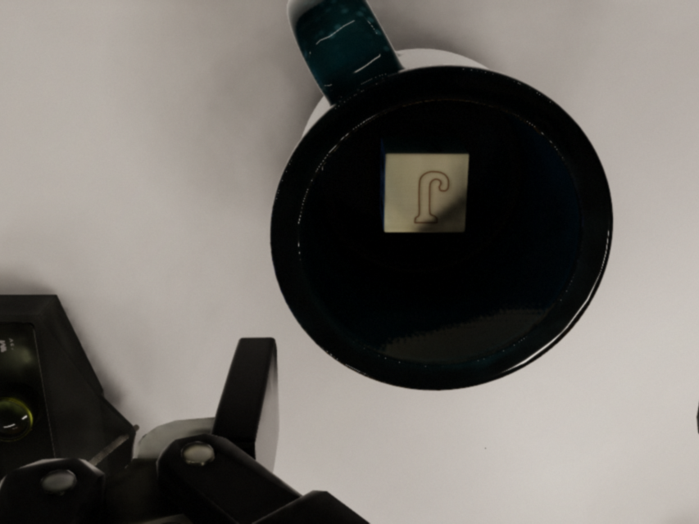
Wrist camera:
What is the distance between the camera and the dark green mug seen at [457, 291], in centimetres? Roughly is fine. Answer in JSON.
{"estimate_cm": 31}
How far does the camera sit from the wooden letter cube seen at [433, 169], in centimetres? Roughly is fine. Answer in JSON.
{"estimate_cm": 29}
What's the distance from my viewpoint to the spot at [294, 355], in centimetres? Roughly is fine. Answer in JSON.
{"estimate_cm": 36}
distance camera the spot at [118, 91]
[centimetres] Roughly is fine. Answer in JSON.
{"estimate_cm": 32}
